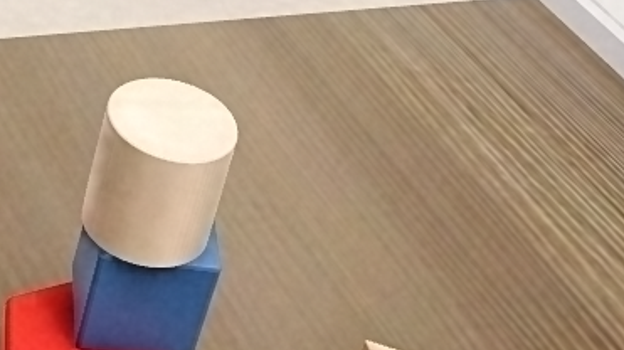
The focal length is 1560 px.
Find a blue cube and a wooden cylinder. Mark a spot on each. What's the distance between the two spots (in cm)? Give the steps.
Blue cube: at (165, 308), depth ~ 35.0 cm
Wooden cylinder: at (165, 190), depth ~ 32.5 cm
Gap across the image ~ 2.6 cm
Depth gap = 35.0 - 32.5 = 2.5 cm
Straight-line distance = sqrt(gap across the image**2 + depth gap**2) = sqrt(2.6**2 + 2.5**2) = 3.6 cm
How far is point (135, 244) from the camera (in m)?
0.335
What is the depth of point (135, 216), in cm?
33.0
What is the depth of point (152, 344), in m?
0.357
